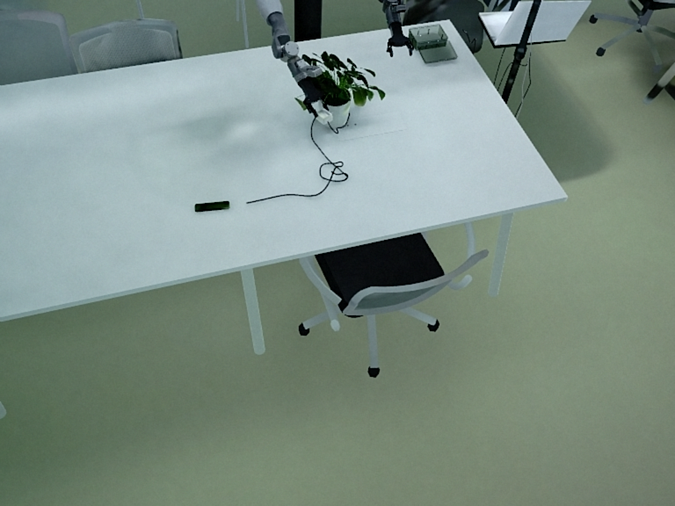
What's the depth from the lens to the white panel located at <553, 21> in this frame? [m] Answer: It's roughly 2.73 meters from the lens.
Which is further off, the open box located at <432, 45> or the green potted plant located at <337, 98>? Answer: The open box is more distant.
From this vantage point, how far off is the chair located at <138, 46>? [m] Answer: 2.80 meters or so.
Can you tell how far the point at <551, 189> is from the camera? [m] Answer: Somewhere near 2.47 meters.
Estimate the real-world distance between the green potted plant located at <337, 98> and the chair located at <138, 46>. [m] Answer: Just about 0.97 meters.
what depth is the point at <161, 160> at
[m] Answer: The camera is 2.47 meters from the point at <161, 160>.
